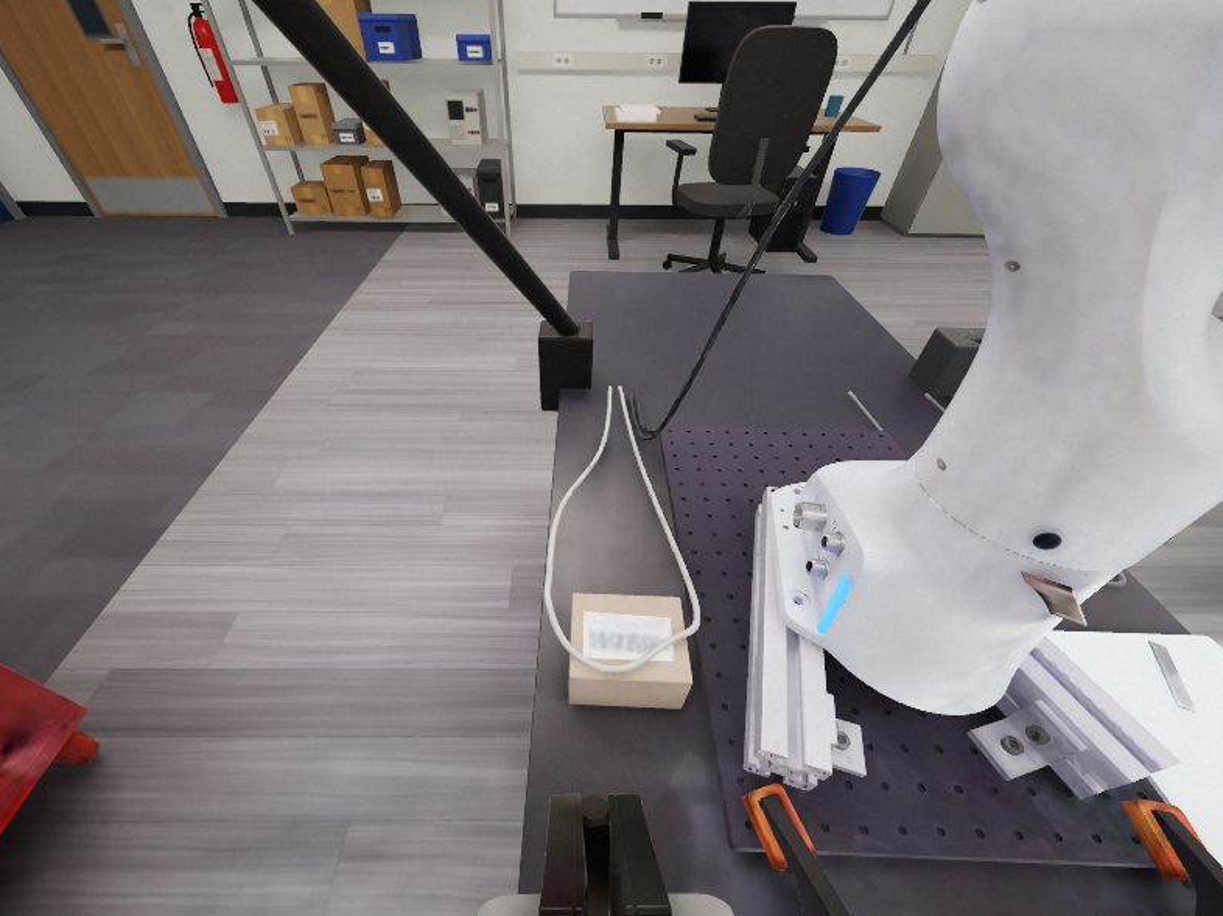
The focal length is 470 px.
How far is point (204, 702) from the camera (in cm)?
107.4
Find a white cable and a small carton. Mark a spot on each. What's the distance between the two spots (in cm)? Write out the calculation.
White cable: pixel (616, 667), depth ≈ 34.6 cm
Small carton: pixel (613, 630), depth ≈ 37.2 cm
Gap in the image plane ≈ 2.0 cm
Depth gap = 37.2 - 34.6 = 2.6 cm
Straight-line distance = √(gap in the image plane² + depth gap²) = √(2.0² + 2.6²) = 3.3 cm
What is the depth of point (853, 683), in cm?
38.2
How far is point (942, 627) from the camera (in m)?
0.288
